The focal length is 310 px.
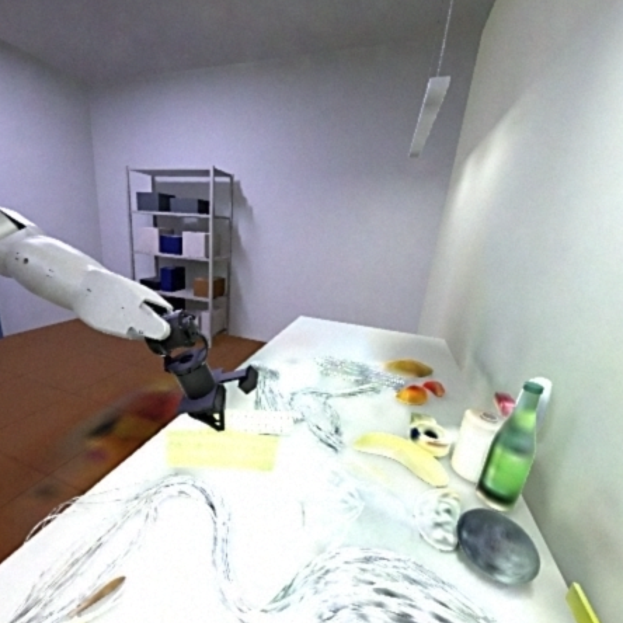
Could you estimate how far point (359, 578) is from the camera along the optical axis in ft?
1.462

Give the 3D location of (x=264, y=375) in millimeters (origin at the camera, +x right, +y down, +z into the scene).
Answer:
(-197, 249, 1108)

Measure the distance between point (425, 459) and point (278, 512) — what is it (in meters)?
0.388

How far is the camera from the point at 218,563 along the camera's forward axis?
0.451 metres

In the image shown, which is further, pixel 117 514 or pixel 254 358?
pixel 254 358

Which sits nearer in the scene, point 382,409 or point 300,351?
point 382,409

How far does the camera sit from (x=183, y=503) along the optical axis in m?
0.553

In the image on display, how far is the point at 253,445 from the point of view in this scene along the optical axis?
1.928 feet

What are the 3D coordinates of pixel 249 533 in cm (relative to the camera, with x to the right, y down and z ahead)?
(-12.2, 40.6, 52.2)

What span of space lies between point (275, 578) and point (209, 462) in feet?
0.763

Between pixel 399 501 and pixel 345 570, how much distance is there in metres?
0.234

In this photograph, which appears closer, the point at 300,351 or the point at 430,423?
the point at 430,423

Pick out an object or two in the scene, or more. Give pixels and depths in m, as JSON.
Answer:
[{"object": "dark grey ellipsoid", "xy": [501, 540], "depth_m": 0.524}, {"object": "green bottle", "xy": [498, 469], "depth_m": 0.675}, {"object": "clear plastic bag", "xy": [331, 514], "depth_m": 0.567}, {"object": "pale yellow tag sheet", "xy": [180, 445], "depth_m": 0.563}]

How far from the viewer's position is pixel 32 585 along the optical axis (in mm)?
370

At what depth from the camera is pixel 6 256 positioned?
0.460 metres

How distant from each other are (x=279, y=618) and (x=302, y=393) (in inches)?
26.15

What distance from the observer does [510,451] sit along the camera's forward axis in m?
0.660

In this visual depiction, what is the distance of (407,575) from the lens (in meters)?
0.476
